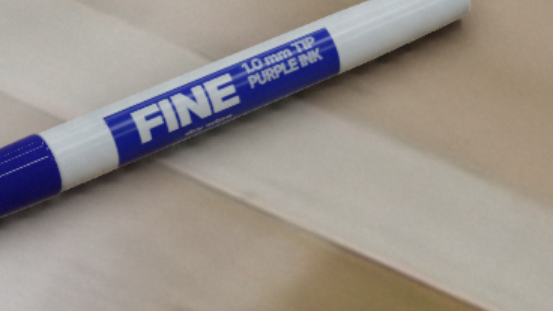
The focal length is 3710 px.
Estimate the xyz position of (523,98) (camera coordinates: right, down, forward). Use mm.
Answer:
(47, -11, 707)

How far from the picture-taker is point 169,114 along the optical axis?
68.8 centimetres

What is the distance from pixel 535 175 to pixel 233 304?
0.06 meters

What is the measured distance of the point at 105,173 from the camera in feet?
2.27

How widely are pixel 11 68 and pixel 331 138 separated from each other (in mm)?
63

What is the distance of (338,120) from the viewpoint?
2.303ft

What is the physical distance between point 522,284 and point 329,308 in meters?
0.04

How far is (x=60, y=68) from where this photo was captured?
70.7 centimetres

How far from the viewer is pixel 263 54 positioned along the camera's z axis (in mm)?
696

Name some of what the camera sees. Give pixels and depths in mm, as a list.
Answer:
- marker [193, 96]: 690 mm

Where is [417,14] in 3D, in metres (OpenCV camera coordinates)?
(0.027, -0.027, 0.706)

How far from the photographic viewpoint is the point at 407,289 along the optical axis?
679 millimetres

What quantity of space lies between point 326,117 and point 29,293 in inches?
2.71

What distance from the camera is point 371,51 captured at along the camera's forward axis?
0.70 meters

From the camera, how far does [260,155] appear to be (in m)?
0.70
